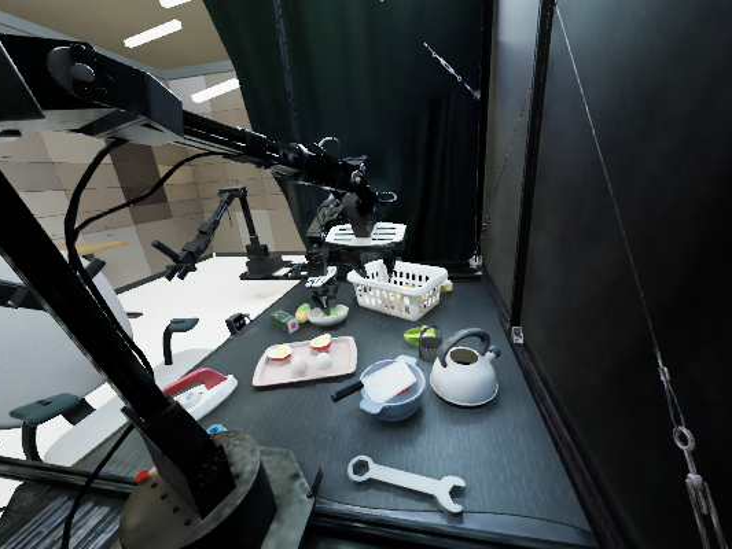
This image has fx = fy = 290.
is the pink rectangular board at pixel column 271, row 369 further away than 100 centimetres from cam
Nope.

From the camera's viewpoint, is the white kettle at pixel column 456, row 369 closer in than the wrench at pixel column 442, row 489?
Nope.

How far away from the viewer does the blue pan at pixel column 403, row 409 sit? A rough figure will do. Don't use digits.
Forty-six centimetres.

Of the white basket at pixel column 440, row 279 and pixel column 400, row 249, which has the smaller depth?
Pixel column 400, row 249.

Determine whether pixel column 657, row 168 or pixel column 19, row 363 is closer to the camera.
Pixel column 657, row 168.

